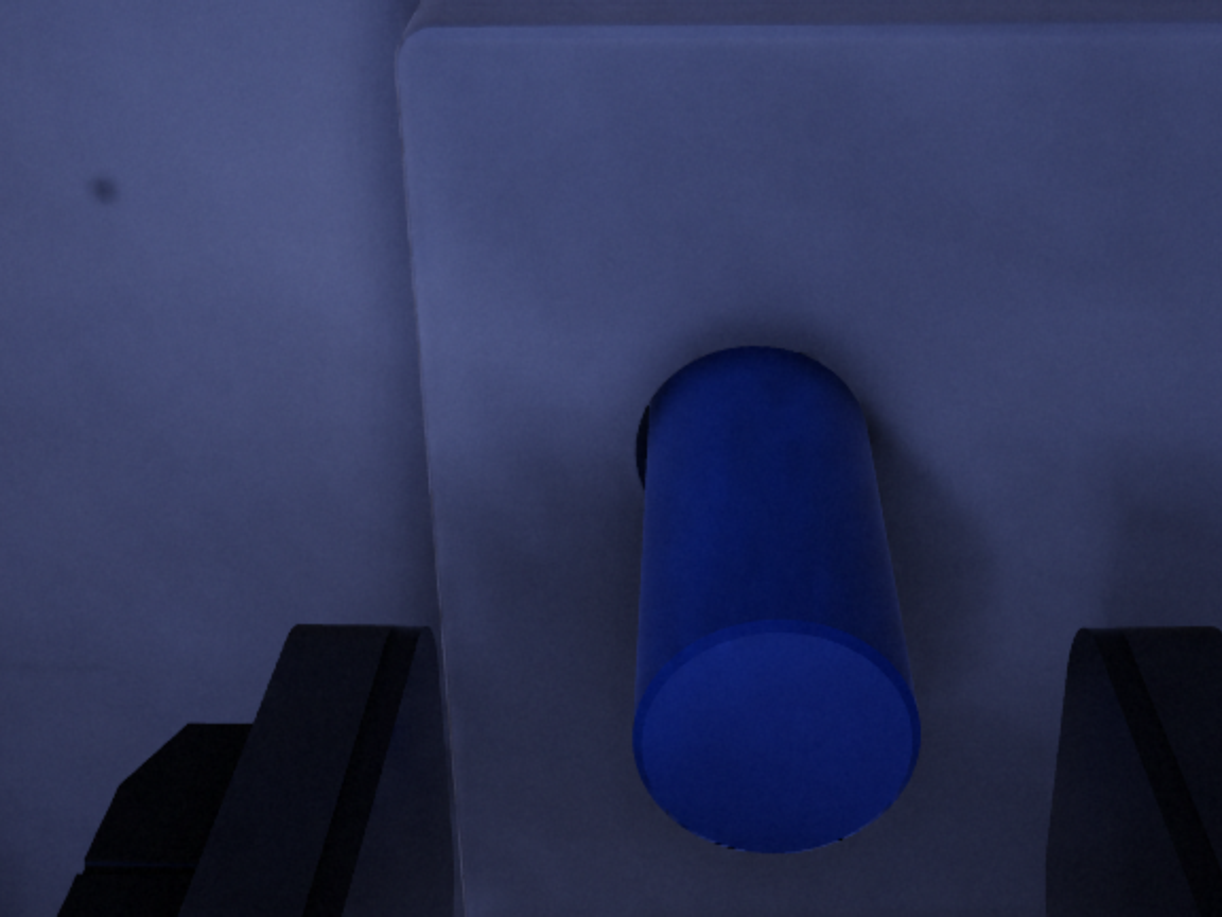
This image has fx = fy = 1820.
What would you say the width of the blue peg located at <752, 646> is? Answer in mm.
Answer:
15 mm.
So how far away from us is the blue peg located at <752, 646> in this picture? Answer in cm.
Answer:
9.8 cm.
